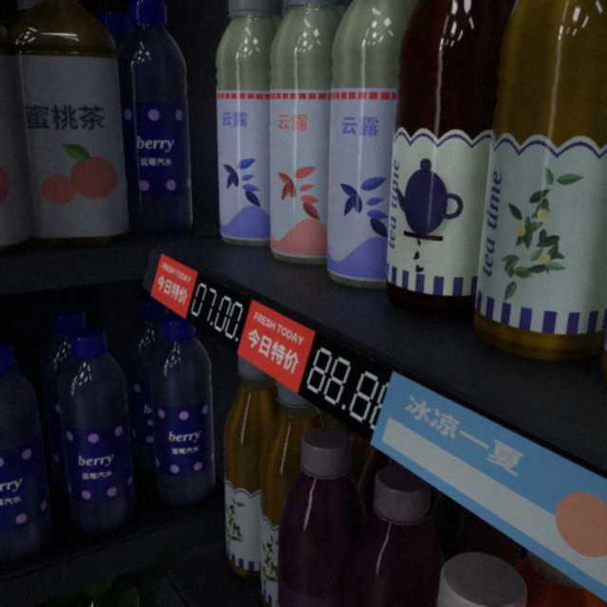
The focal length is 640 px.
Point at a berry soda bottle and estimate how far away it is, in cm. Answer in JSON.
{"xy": [182, 477], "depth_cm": 69.3}
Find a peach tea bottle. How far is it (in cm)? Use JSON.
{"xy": [56, 149], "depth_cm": 53.8}
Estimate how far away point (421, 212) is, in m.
0.314
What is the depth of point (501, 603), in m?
0.273
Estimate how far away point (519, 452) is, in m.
0.208
